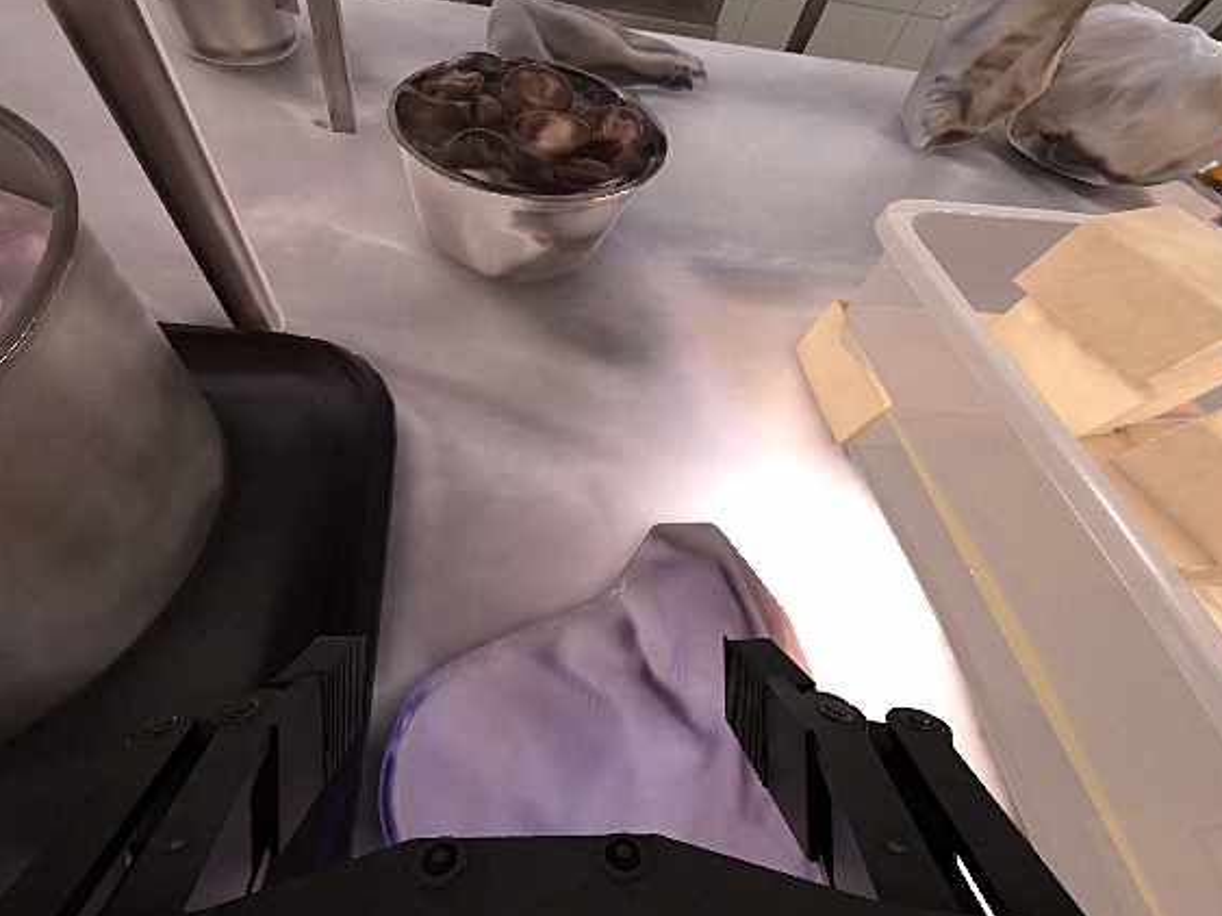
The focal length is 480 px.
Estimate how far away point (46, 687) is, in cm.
15.2
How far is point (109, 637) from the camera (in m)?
0.16
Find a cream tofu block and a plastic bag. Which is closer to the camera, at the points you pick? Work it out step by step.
Cream tofu block: at (1112, 281), depth ≈ 22.7 cm
Plastic bag: at (997, 53), depth ≈ 49.3 cm
Depths: 22.7 < 49.3
Closer to the camera: cream tofu block
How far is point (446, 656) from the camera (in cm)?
20.6
